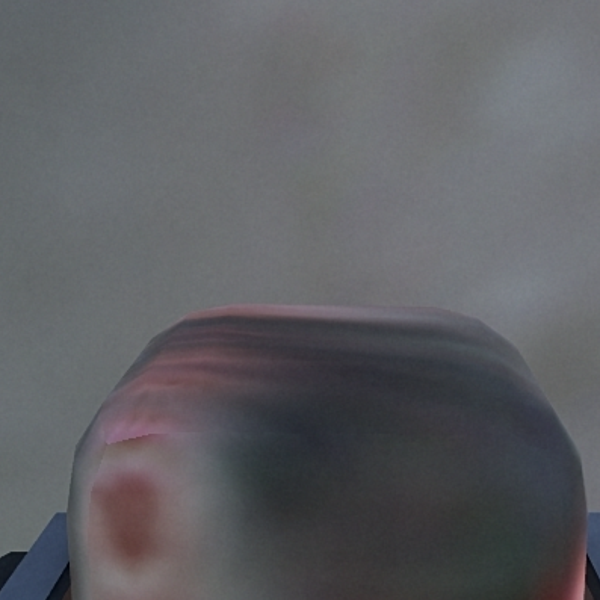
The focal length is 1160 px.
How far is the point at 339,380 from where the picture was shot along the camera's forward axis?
108 mm

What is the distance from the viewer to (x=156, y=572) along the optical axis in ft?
0.333

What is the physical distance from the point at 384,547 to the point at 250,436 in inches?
0.61

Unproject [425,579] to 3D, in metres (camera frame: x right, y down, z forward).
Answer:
(0.011, 0.025, 0.100)

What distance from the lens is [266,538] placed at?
10.0cm

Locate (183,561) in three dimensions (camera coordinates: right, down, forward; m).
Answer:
(-0.010, 0.023, 0.101)

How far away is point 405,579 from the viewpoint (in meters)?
0.100

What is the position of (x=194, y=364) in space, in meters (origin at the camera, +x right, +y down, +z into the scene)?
(-0.010, 0.006, 0.111)

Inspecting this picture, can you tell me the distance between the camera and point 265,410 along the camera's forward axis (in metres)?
0.104

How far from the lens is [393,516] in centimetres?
10.0

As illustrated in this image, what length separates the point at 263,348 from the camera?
0.117 metres

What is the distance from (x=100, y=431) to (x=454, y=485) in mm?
33

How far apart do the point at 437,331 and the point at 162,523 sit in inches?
1.56

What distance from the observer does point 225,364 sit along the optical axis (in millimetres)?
111

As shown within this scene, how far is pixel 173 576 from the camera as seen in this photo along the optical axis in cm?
10.1

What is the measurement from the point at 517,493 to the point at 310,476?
0.060 ft

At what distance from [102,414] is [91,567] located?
14 mm
